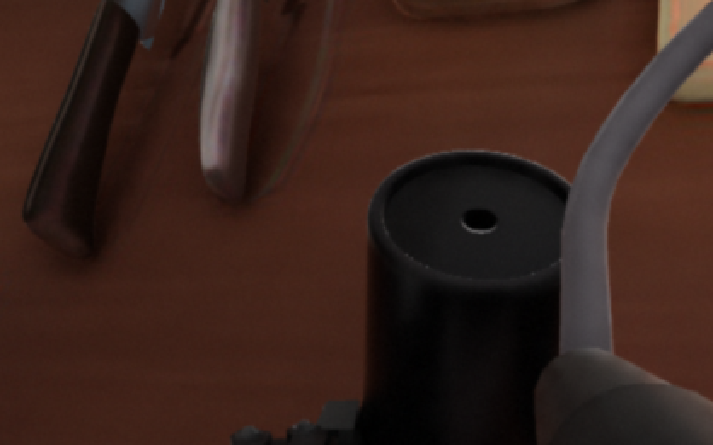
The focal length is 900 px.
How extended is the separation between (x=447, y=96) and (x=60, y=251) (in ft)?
0.59

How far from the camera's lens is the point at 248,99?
39.7cm

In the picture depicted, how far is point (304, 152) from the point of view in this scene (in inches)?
15.77

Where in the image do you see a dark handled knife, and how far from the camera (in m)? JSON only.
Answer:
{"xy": [118, 28], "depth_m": 0.428}

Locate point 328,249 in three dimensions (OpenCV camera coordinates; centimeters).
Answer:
(-1.1, 1.1, 36.5)

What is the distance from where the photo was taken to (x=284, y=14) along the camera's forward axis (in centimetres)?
46.2

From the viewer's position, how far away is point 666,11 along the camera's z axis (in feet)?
1.14

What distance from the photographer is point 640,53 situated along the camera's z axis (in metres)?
0.37

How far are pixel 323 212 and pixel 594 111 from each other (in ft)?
0.39

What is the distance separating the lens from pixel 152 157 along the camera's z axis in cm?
43.1

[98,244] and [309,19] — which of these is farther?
[309,19]

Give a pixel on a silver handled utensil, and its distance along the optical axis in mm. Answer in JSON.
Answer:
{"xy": [220, 91], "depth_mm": 383}

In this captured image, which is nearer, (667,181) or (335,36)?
(667,181)

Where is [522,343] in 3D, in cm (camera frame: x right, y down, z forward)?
(2.8, 2.1, 15.1)

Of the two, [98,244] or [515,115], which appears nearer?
[515,115]

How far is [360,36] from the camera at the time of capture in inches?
17.05

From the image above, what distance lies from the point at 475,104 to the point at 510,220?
232 mm

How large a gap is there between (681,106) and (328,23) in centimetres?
18.1

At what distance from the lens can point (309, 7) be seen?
45.8cm
